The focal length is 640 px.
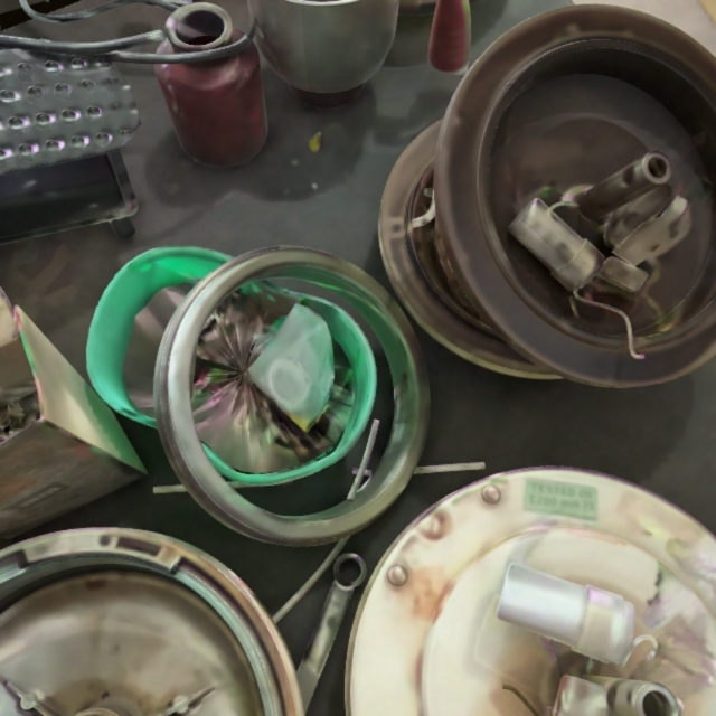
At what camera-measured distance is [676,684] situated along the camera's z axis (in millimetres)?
272

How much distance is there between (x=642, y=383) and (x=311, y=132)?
29.3 cm

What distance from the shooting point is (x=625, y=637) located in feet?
0.795

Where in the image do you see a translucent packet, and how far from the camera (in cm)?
(298, 386), 33.2 cm

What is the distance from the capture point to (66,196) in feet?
1.208

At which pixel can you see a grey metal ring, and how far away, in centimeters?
(399,452), 36.3 centimeters

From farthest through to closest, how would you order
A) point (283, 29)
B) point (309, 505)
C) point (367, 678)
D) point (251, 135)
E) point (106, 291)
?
1. point (251, 135)
2. point (283, 29)
3. point (309, 505)
4. point (106, 291)
5. point (367, 678)

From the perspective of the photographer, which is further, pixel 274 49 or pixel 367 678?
pixel 274 49

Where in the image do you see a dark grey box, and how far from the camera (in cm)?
[63,132], 33.8 cm

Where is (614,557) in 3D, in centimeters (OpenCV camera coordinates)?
(11.6, 9.0, 29.1)

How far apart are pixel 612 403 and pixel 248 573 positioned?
24.0 centimetres

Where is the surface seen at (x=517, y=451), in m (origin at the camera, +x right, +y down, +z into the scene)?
(0.095, 0.056, 0.385)

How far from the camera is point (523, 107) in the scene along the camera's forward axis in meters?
0.330

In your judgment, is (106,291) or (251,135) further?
(251,135)

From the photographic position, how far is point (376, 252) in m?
0.434

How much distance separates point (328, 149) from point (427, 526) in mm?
288

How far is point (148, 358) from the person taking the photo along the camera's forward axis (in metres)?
0.357

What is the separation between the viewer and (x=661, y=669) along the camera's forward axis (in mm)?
274

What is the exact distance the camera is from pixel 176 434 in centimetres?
29.3

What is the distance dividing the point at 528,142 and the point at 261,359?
180 mm
